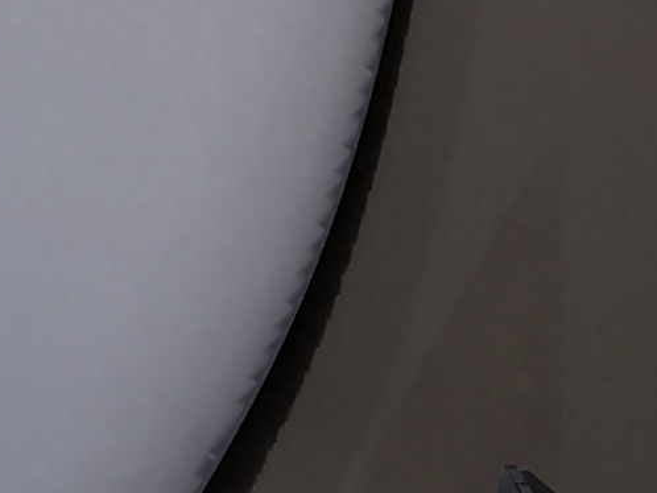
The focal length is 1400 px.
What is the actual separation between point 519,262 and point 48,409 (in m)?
0.098

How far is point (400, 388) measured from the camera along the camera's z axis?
28.6 centimetres

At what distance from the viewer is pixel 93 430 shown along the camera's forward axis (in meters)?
0.263

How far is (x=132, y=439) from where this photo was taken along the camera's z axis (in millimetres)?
264

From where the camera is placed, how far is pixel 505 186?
0.288 m

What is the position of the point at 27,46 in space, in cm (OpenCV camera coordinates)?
(-5.8, -3.8, 26.5)

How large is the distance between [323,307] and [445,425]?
0.110 feet

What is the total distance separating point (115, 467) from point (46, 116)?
0.067m

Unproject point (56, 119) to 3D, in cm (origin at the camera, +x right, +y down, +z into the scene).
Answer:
(-5.2, -2.4, 26.4)

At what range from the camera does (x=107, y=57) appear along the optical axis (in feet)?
0.870

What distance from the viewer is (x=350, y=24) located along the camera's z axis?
27.1cm

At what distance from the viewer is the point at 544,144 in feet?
0.946

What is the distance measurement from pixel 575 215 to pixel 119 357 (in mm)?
96

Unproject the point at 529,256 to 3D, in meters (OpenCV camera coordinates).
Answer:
(0.040, 0.002, 0.288)

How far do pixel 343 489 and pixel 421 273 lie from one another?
46 mm

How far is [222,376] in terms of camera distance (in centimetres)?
26.7

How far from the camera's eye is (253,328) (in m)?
0.268
